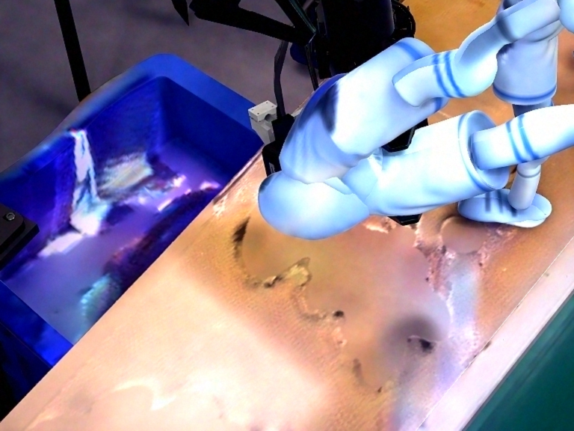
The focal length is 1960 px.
How long would a straight line from point <311, 235> to the figure legs located at <344, 188> be? Reply in plain English. -> It's about 0.05m.
Tell me how far into the scene point <311, 235> sits, measured from the camera. Reply in plain English. -> Point <311, 235> sits about 1.48m away.
In this image, is point <98, 111> over 4m away from the camera? Yes or no? -> No
Calculate the distance from point <68, 11> to point <344, 169>. Reply in plain English. -> Just about 1.48m.
I want to know how far point <65, 258> is from the camera. Reply in plain English. -> That's 2.25m.
What's the range from the camera to point <414, 22>? Reply in plain English. -> About 1.65m from the camera.
Which has the larger depth value, point <36, 272> or the figure legs located at <344, 188>? Reply in plain English. -> point <36, 272>
Need to know if point <68, 11> is further from the camera than point <344, 169>. Yes or no? -> Yes
